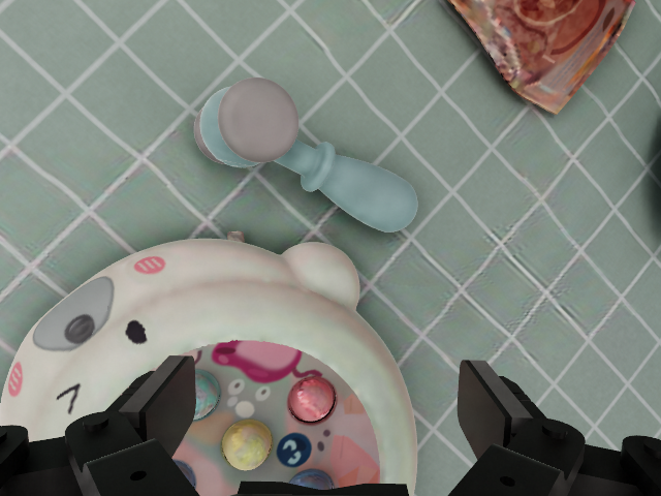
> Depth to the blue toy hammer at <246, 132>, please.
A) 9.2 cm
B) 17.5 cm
B
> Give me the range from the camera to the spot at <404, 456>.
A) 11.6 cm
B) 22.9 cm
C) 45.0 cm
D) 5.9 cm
B
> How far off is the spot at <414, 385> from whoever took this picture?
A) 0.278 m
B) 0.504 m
A
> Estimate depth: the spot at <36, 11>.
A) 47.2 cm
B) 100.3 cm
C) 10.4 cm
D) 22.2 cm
D
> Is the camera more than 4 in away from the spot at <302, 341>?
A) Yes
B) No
A
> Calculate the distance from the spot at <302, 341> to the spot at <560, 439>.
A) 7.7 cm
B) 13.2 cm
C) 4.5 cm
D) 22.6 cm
B
